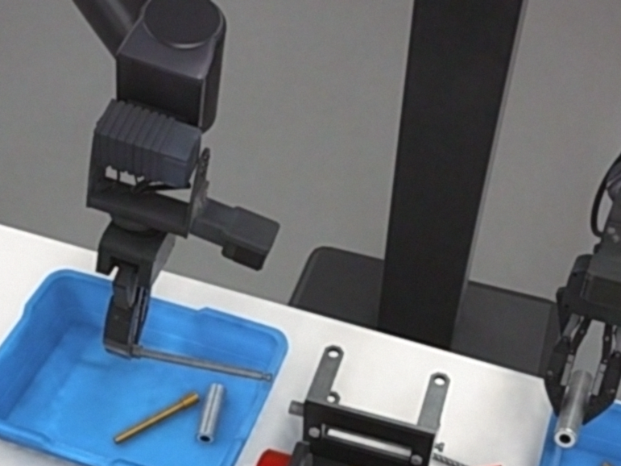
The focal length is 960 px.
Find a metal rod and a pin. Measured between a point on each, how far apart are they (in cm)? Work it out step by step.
Metal rod: pixel (139, 351), depth ≈ 101.4 cm
Pin: pixel (173, 409), depth ≈ 114.6 cm
Difference in the image plane ≈ 7.5 cm
Depth difference = 114.6 - 101.4 = 13.2 cm
Total distance = sqrt(difference in the image plane^2 + depth difference^2) = sqrt(7.5^2 + 13.2^2) = 15.2 cm
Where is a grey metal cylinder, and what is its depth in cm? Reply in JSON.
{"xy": [565, 439], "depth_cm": 98.8}
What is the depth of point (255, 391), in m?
1.183
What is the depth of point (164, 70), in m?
0.812
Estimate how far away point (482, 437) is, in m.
1.158
